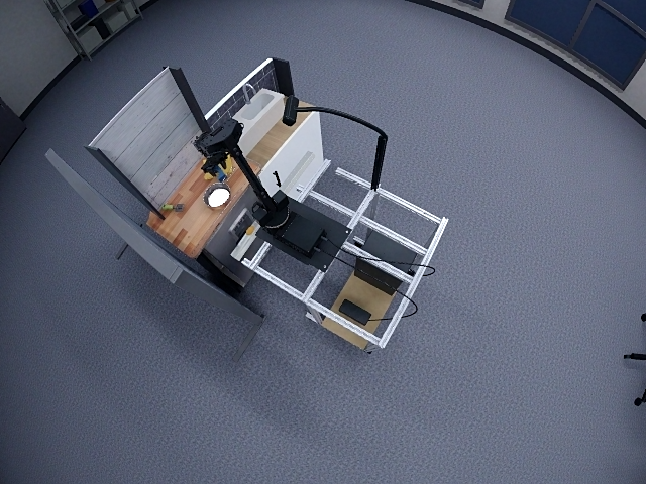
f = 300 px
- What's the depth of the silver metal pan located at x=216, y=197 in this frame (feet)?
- The depth is 3ft.
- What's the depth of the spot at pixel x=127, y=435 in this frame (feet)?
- The depth is 4ft.
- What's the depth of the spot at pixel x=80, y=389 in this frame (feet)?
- The depth is 4ft.
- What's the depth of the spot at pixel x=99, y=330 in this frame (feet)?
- The depth is 5ft.
